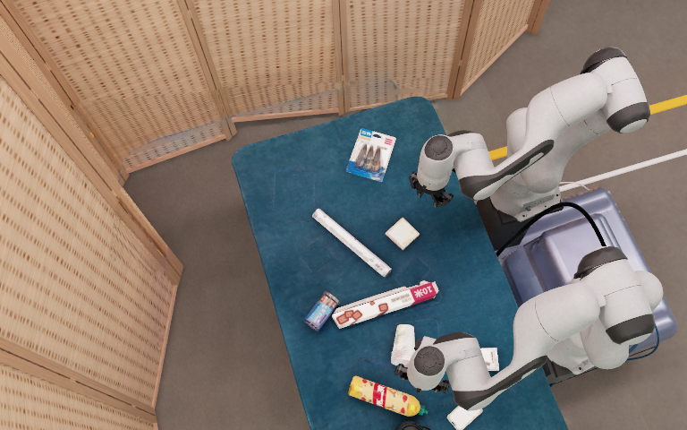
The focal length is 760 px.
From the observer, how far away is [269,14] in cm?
266.1

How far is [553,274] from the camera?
2.396m

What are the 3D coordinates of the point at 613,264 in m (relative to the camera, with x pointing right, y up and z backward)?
(0.581, -0.107, -1.630)

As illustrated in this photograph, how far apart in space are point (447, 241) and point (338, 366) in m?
0.528

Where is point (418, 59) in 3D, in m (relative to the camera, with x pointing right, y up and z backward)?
(0.306, 0.636, -3.104)

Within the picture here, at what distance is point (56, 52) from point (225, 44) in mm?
596

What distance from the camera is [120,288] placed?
2481 millimetres

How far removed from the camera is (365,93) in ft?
10.847

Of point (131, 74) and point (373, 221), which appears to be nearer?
point (373, 221)

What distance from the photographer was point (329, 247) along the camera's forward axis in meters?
2.422

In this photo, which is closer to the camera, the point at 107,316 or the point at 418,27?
the point at 107,316

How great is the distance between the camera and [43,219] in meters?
1.885

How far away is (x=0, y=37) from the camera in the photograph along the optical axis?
1585 mm

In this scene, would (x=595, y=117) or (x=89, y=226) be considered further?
(x=89, y=226)

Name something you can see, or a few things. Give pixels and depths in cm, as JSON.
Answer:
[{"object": "long white box", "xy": [345, 317], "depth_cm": 229.8}, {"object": "yellow bottle", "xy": [374, 391], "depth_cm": 219.9}, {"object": "white roll", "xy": [322, 217], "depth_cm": 242.3}]

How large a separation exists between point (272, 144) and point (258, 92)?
63.7 cm

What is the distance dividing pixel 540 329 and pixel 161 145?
206.3 cm

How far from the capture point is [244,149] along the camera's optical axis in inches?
100.61
